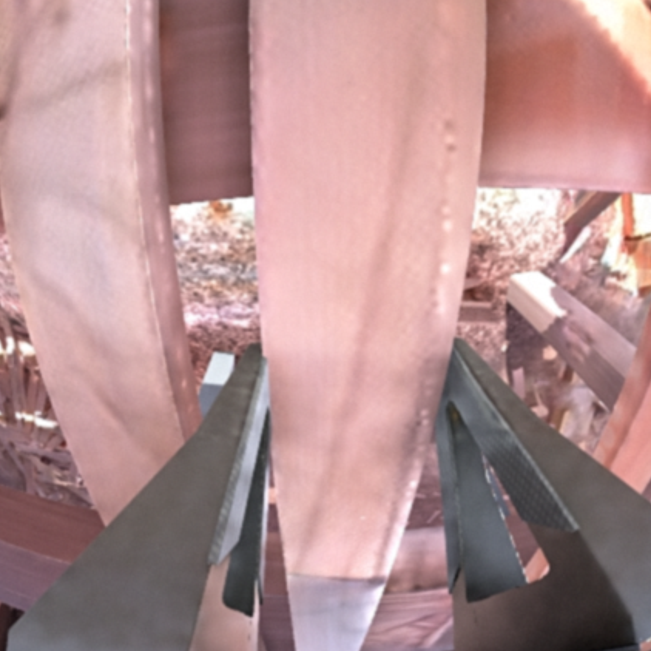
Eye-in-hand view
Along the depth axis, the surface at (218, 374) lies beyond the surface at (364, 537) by 0.611 meters.
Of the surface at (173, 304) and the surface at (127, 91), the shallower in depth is the surface at (127, 91).
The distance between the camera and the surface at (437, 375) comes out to 0.093 meters.
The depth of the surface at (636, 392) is 0.117 meters.
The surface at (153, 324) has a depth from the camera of 0.089 meters.
